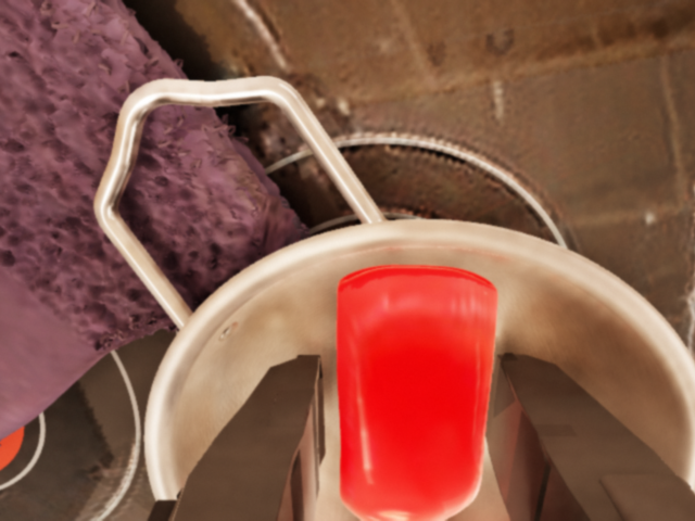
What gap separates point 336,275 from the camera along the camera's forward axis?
93 mm

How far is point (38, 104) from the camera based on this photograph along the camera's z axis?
70 mm

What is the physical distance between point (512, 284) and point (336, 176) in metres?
0.046

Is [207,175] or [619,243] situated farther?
[619,243]

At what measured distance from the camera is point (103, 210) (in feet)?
0.230

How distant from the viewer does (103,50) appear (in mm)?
66

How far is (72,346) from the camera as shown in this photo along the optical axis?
0.086 metres

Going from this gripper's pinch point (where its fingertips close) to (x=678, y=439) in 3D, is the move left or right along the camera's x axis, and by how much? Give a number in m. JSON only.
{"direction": "right", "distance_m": 0.044}

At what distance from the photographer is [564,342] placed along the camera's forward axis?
0.317ft

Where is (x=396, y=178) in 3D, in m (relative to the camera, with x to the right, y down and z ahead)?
(0.010, -0.016, 0.093)

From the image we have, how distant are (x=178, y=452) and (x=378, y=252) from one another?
5.3cm

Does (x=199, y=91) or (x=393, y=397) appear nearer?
(x=199, y=91)

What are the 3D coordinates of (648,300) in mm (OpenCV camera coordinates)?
(67, 9, 102)

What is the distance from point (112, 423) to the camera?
0.390 ft

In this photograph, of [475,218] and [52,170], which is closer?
[52,170]

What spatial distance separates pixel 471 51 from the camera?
8.4 cm

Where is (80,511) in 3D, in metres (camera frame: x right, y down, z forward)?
(-0.073, 0.069, 0.131)

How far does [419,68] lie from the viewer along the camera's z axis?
0.281 feet

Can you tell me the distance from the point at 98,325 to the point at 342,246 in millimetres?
46

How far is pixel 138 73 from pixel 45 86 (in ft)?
0.045

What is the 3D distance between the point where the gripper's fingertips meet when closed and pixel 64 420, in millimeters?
85

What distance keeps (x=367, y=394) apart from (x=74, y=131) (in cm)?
6.3

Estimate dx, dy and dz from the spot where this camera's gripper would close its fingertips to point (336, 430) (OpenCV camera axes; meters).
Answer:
(-0.015, 0.013, 0.012)

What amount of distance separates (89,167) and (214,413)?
0.053m

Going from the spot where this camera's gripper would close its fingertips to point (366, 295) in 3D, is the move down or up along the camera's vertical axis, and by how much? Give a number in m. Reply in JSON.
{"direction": "up", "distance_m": 0.023}
